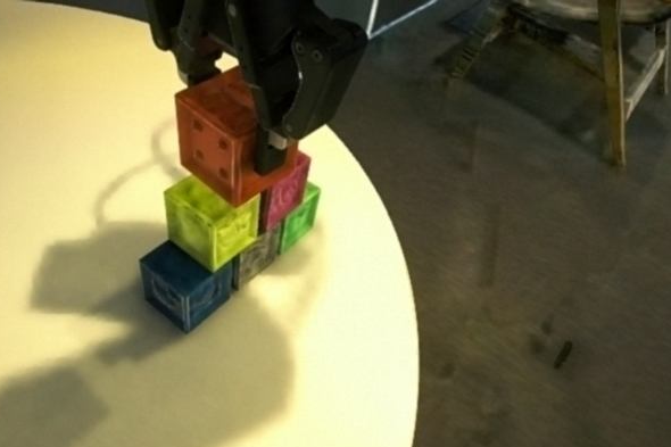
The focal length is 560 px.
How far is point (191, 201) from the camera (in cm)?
42.5
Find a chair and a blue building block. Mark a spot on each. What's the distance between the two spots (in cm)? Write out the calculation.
Chair: pixel (621, 110), depth ≈ 189.3 cm
Blue building block: pixel (197, 295), depth ≈ 45.0 cm
Offset in the image plane ≈ 132.5 cm
Depth offset = 189.3 - 45.0 = 144.3 cm
Distance = sqrt(offset in the image plane^2 + depth offset^2) = sqrt(132.5^2 + 144.3^2) = 195.9 cm
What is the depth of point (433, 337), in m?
1.403
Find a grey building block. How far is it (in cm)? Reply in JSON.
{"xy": [243, 261], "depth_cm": 48.7}
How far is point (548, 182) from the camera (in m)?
1.884
